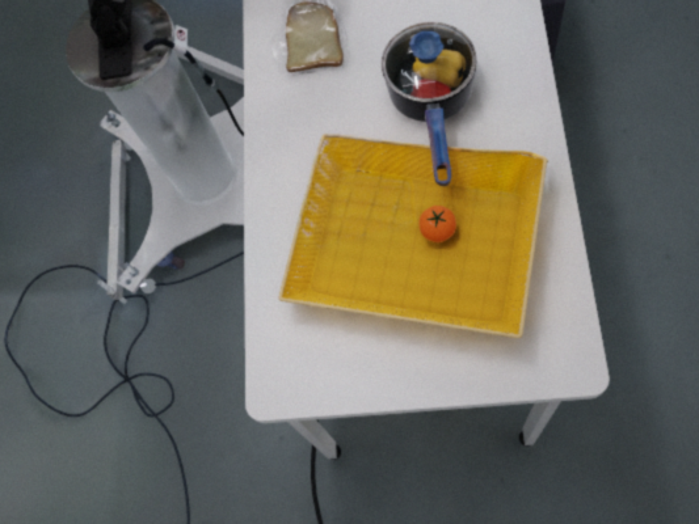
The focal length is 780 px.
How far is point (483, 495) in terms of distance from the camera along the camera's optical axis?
1.945 m

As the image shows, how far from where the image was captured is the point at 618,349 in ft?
6.682

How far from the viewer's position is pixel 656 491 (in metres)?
1.901

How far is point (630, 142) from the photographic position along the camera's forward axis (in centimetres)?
224.6

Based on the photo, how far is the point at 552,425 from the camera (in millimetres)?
1987

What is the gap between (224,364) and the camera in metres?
2.149

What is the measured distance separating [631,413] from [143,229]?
1448 mm

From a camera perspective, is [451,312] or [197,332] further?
[197,332]

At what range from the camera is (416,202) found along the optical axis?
1.418 meters

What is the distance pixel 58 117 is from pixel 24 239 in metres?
0.429

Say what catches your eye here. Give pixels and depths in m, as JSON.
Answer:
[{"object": "clear glass pot lid", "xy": [425, 63], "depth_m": 1.411}, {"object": "yellow basket", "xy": [345, 263], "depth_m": 1.391}, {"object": "bread slice", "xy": [324, 32], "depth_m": 1.565}, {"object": "dark blue pot", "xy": [439, 112], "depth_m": 1.398}, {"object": "tomato", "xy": [441, 216], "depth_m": 1.346}]

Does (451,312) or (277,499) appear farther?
(277,499)

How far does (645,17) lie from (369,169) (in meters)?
1.396

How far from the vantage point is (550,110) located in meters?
1.466

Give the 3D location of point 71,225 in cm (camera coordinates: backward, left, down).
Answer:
(-236.9, 84.4, -10.9)

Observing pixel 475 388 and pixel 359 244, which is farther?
pixel 359 244

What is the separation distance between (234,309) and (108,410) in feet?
1.438

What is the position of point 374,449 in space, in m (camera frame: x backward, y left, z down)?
(-2.017, -0.064, 0.484)
